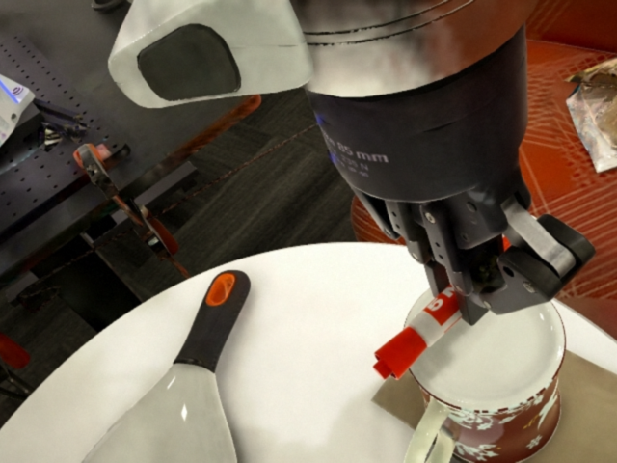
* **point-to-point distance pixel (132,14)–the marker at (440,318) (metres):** 0.204
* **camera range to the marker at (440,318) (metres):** 0.302
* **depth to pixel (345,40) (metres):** 0.147
